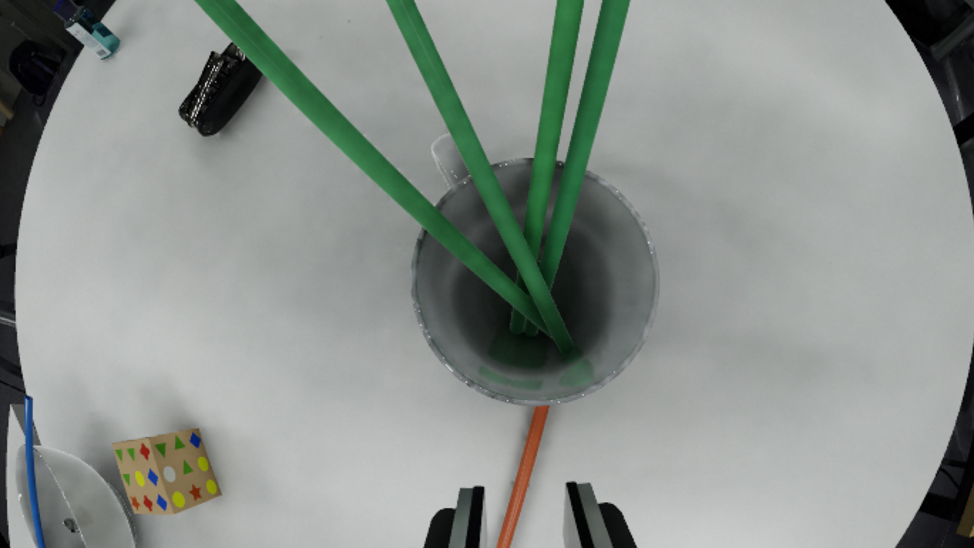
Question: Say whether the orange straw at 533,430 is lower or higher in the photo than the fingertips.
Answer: higher

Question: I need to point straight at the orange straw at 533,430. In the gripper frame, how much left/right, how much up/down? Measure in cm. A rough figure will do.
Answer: right 1 centimeter; down 3 centimeters

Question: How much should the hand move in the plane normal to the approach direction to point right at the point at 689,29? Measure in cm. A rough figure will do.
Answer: right 14 centimeters, then up 25 centimeters

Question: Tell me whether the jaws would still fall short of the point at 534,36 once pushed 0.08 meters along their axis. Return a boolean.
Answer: true

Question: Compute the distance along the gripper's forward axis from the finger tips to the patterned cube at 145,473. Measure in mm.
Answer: 61 millimeters

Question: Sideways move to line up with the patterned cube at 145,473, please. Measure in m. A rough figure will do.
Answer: left 0.24 meters

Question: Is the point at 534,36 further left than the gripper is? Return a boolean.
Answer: false

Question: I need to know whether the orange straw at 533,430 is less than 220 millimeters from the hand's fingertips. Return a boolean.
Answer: true

